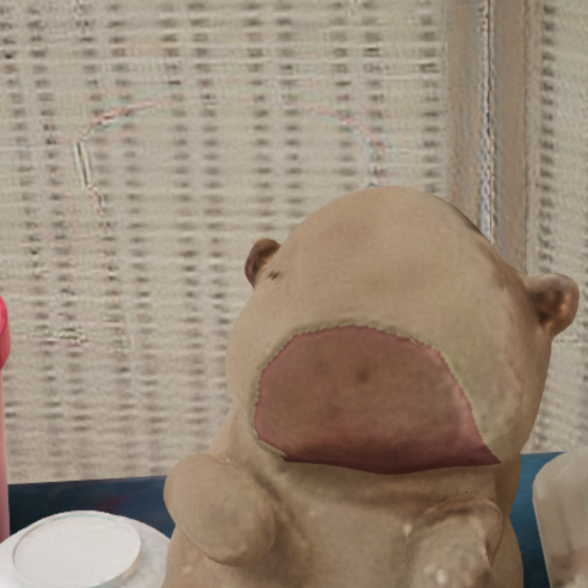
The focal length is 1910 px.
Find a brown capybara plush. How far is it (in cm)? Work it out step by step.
Pixel: (313, 519)
Edges: (210, 444), (515, 497)
Size in pixels = √((515 − 210)² + (497 − 444)²) = 310 px
True size ≈ 11.4 cm
Distance = focal length × true size ÷ size in pixels = 1910 × 11.4 ÷ 310 = 70.2 cm
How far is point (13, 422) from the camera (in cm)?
156.7
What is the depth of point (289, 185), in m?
1.42
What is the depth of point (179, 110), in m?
1.40
